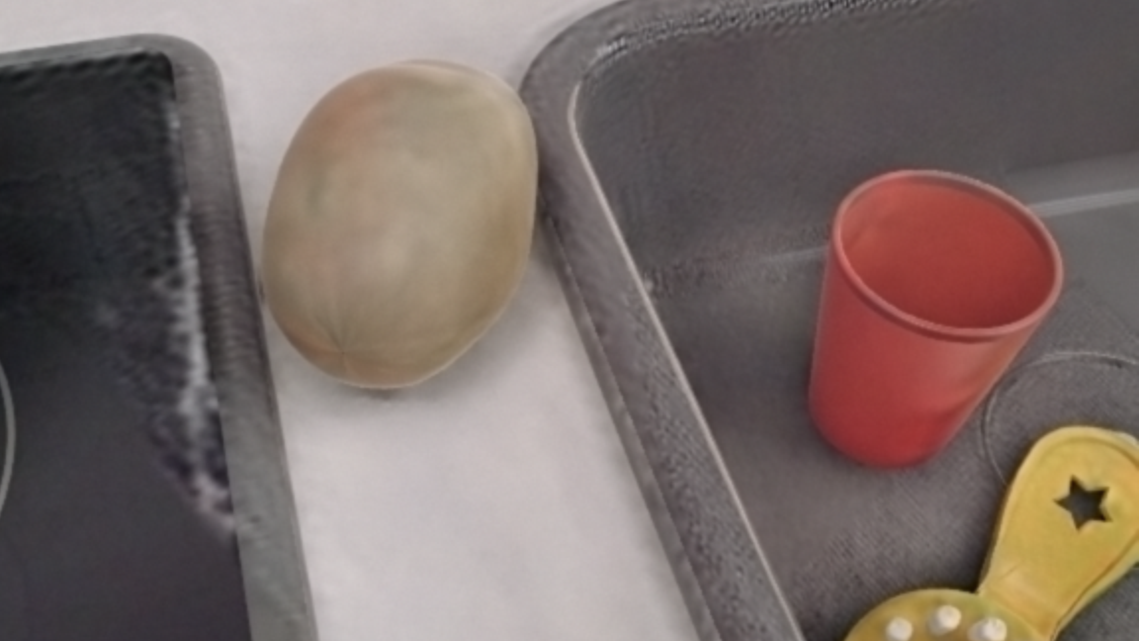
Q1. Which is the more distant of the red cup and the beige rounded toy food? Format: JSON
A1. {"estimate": "red cup"}

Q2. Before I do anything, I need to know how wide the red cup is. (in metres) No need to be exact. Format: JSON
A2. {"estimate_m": 0.04}

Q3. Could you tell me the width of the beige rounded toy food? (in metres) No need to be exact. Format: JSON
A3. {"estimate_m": 0.04}

